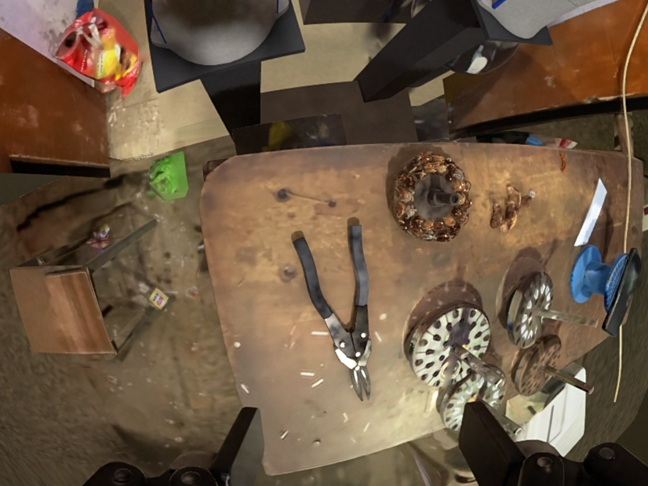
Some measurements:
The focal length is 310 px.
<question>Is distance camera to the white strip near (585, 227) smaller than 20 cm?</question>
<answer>No.</answer>
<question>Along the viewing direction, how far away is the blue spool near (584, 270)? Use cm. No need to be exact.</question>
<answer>About 51 cm from the camera.</answer>
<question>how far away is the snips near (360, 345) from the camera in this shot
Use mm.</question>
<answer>Maybe 423 mm.</answer>
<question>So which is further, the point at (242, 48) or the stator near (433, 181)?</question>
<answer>My answer is the stator near (433, 181).</answer>
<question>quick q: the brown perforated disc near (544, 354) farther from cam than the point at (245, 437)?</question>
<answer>Yes.</answer>
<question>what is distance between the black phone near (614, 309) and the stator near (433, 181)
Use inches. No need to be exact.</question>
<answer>Somewhere around 19 in.</answer>
